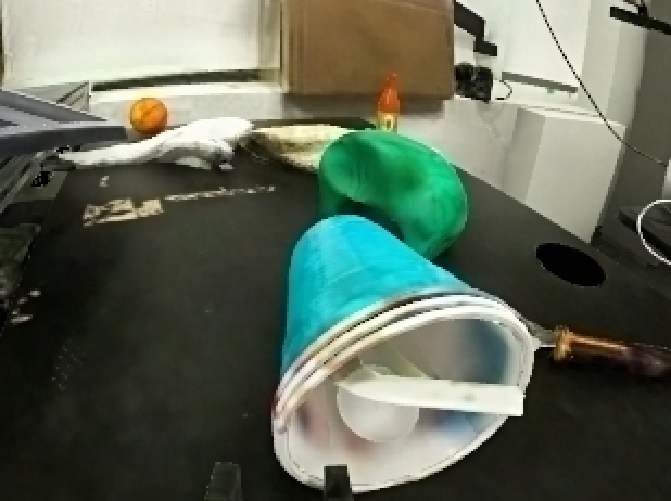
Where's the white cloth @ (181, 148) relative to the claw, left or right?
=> left
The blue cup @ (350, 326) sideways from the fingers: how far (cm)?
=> right 2.0 centimetres
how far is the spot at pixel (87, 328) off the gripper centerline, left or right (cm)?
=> left 11.7 centimetres
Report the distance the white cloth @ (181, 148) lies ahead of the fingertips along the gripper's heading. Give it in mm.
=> around 336 millimetres
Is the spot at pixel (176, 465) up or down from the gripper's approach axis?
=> down
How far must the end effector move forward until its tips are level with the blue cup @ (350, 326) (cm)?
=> around 1.2 centimetres
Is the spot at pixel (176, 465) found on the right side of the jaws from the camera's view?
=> no
